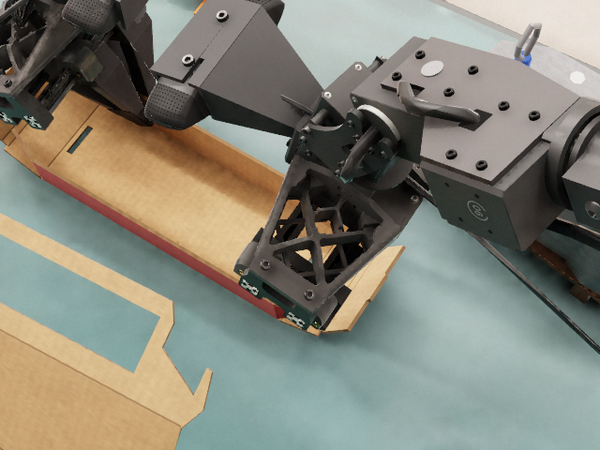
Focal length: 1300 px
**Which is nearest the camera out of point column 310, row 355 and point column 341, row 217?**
point column 341, row 217

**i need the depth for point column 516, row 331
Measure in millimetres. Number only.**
846

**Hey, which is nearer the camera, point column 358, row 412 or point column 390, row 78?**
point column 390, row 78

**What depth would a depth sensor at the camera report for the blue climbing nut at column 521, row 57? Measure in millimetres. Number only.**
787

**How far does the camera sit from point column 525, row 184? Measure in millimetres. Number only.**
508

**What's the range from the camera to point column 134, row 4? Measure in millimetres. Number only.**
744

